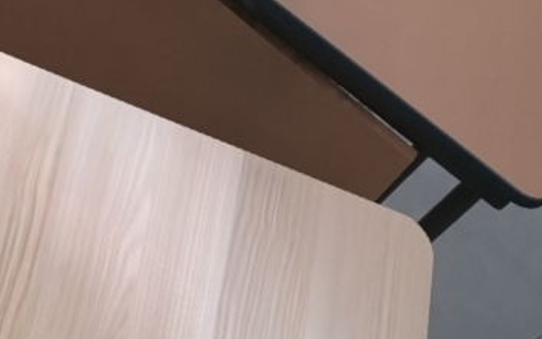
camera-nearest of the spot at column 446, row 258 and the spot at column 521, row 135	the spot at column 521, row 135
camera-nearest of the spot at column 289, row 319 and the spot at column 9, row 26	the spot at column 289, row 319
camera-nearest of the spot at column 535, row 246 and the spot at column 200, row 309	the spot at column 200, row 309
the spot at column 125, row 52 camera depth	1.69 m
the spot at column 521, row 135 to the spot at column 535, row 246 straight line	1.05 m
range the spot at column 446, row 258 to the spot at column 289, row 319	1.17 m
real distance the spot at column 125, row 52 to the spot at column 9, row 26	0.16 m
